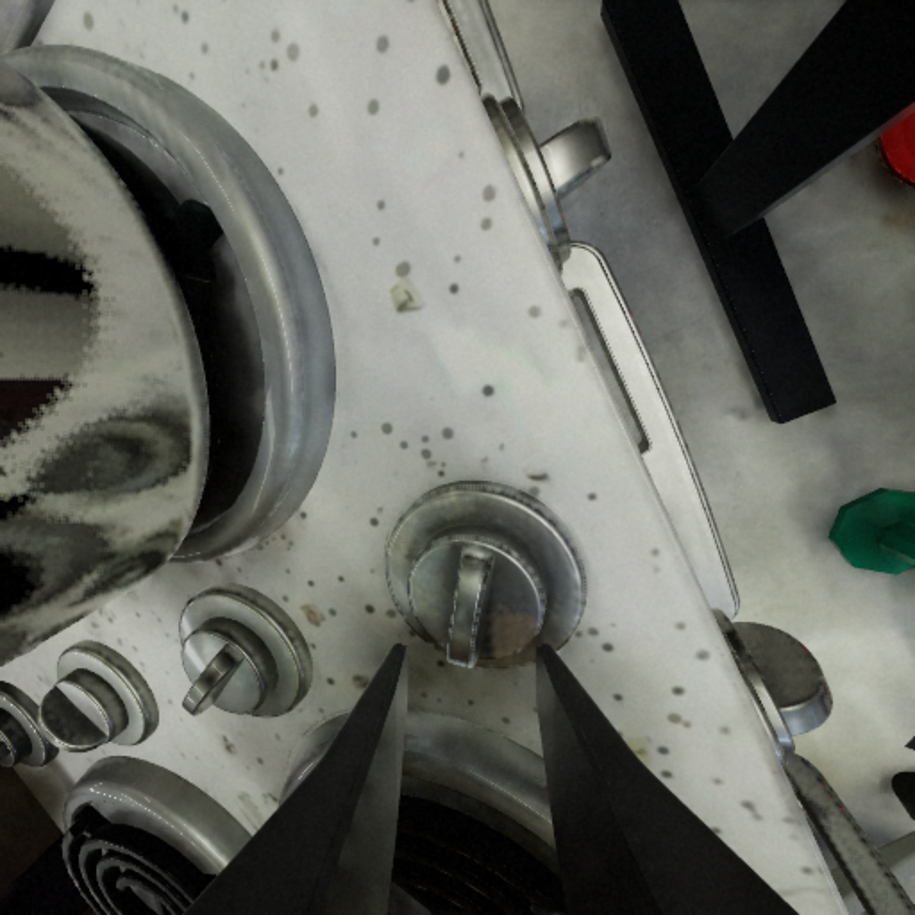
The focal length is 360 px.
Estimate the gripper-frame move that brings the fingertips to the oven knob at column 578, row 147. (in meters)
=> right by 0.029; up by 0.125; forward by 0.026
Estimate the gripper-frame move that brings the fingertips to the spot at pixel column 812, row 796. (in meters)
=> right by 0.184; down by 0.139; forward by 0.109
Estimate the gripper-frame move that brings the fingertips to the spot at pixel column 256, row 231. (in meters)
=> left by 0.045; up by 0.092; forward by 0.005
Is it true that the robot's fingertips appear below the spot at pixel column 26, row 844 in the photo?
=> no
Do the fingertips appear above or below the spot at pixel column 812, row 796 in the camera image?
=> above
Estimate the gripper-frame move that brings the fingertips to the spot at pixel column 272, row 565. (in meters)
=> left by 0.062; up by 0.008; forward by 0.041
